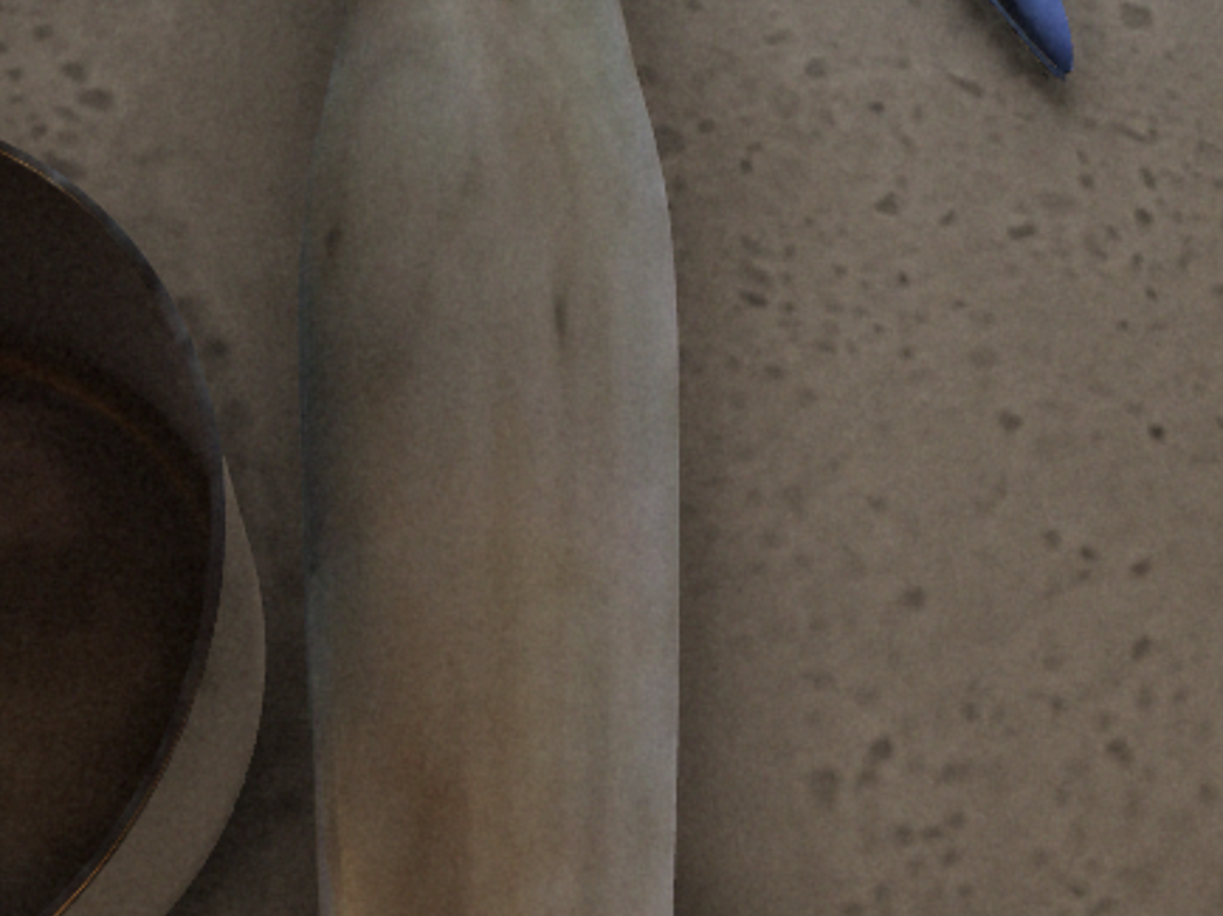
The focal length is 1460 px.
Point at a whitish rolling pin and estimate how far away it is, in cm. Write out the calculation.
Pixel: (477, 274)
Opposite edges: (301, 477), (678, 477)
Apparent size = 678 - 301 = 377 px
True size: about 3.5 cm
Depth = focal length * true size / apparent size = 1460 * 3.5 / 377 = 13.6 cm
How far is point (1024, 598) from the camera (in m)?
0.154
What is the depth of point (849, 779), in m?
0.146
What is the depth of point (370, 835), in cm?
11.5
